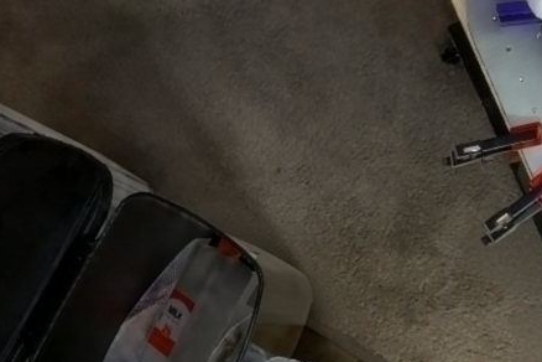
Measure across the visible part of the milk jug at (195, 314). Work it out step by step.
True span ≈ 10.7 cm
Edges: (168, 300), (224, 329)
Span in the image = √((224 - 168)² + (329 - 300)²) = 63 px
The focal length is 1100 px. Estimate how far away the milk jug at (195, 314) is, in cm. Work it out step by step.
Distance from the camera = focal length · true span / span in the image = 1100 · 10.7 / 63 = 186.8 cm
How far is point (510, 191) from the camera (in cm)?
206.9
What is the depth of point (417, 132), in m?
2.090
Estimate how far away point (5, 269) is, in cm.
147.4
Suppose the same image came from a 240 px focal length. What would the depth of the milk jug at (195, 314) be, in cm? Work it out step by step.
Distance from the camera = focal length · true span / span in the image = 240 · 10.7 / 63 = 40.8 cm
